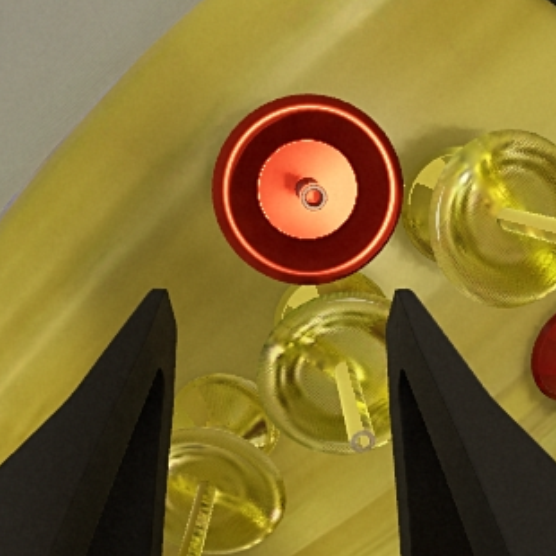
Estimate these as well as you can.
Input: Farther one, the spot at (124, 417) or the gold candle holder located at (456, 201)? Reply in plain English.
Output: Probably the gold candle holder located at (456, 201).
Input: How far is the tall red candle holder located at (339, 183) from me, looking through this camera (cm)? Roughly is fine. Reply in plain English.
Output: Estimated at 20 cm.
Input: What's the depth to the spot at (153, 429) (cm)? Roughly is fine. Reply in plain English.
Output: Maybe 9 cm.
